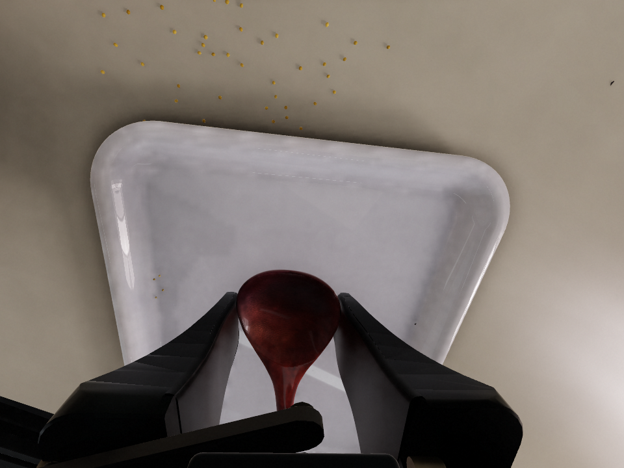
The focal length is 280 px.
### The surface at (578, 130): more than 70 mm from the lens or not? Reply YES or NO.
YES.

### the surface at (119, 66) vs the surface at (25, 344), which is further away
Reply in plain English.
Of the surface at (119, 66) and the surface at (25, 344), the more distant from the viewpoint is the surface at (25, 344).

### Estimate the true distance between the surface at (140, 66) and the surface at (567, 359). (Unit: mm) Reply in plain English.
Taking depth into account, the surface at (140, 66) and the surface at (567, 359) are 307 mm apart.

